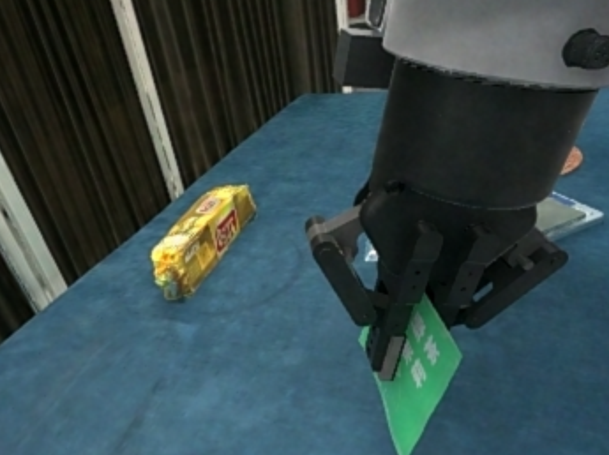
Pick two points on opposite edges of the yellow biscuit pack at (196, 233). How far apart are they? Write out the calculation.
Real size ≈ 6.6 cm
Endpoints: (180, 220), (223, 255)
Size in the image = √((223 - 180)² + (255 - 220)²) = 55 px
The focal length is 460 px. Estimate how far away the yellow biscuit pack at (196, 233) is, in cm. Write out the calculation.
Depth = focal length · real size / size in the image = 460 · 6.6 / 55 = 55.2 cm
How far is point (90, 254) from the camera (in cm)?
72.9
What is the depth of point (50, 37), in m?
0.666
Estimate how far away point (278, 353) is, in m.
0.396
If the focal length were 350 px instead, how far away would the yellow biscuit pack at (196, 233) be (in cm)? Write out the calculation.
Depth = focal length · real size / size in the image = 350 · 6.6 / 55 = 42.0 cm
